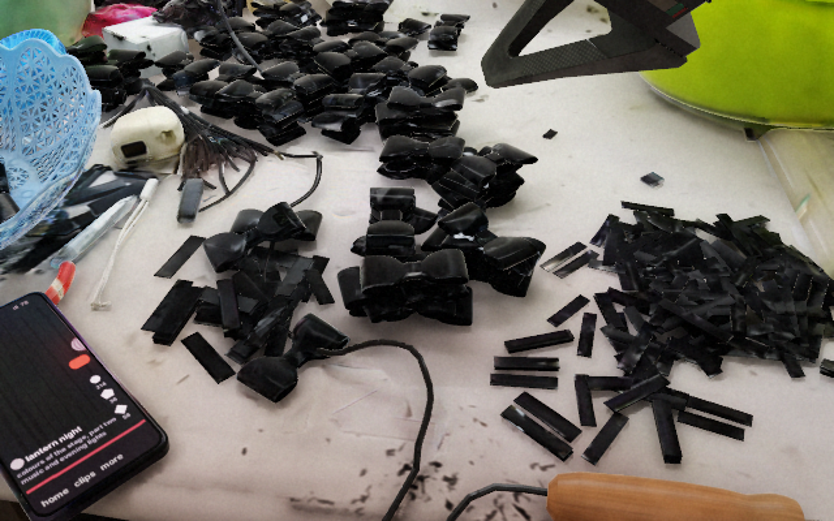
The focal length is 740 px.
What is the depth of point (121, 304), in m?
0.483
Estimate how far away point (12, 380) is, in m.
0.409
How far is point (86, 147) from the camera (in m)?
0.483
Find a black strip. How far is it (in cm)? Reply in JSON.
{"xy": [620, 421], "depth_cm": 40.3}
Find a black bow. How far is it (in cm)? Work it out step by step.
Pixel: (365, 50)
Edges: (320, 66), (380, 48)
Apparent span = √((380 - 320)² + (66 - 48)²) = 63 px
Actual span ≈ 6.3 cm
Distance from the camera = focal length · actual span / apparent span = 740 · 6.3 / 63 = 74.0 cm
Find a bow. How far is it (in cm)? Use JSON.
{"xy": [392, 233], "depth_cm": 47.8}
